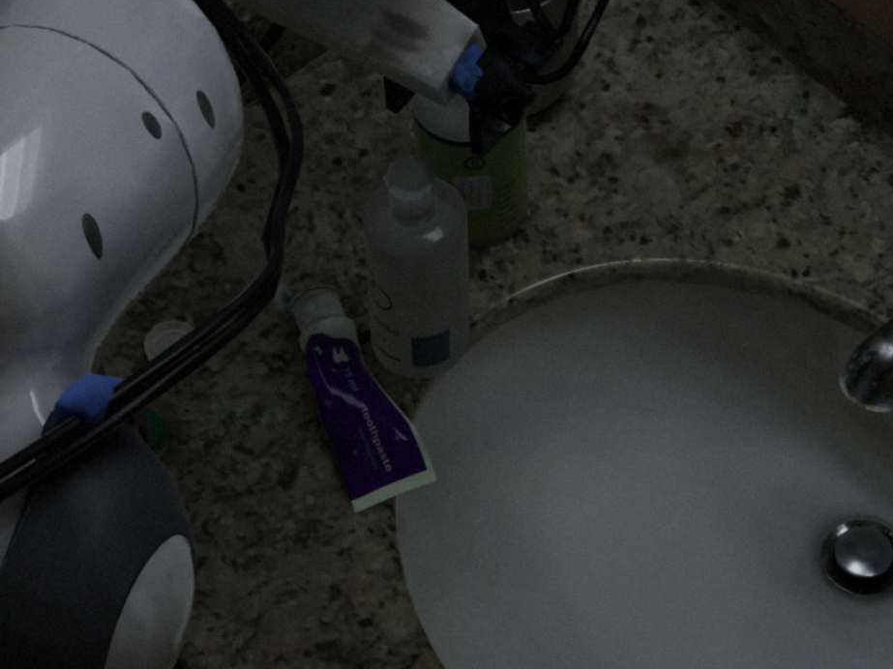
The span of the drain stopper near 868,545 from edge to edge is 0.04 meters.
